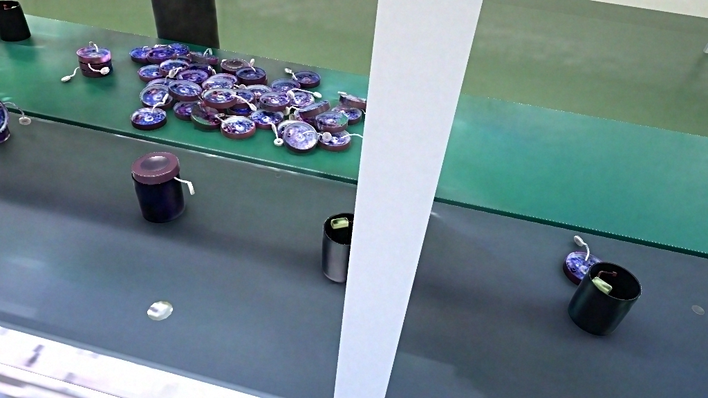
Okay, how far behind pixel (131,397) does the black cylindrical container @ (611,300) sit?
7.5 cm
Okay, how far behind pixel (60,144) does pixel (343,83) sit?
24.0 cm
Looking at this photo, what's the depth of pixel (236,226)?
70.0 cm
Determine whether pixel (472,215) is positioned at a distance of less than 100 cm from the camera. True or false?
true
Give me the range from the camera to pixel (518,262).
69.3 cm
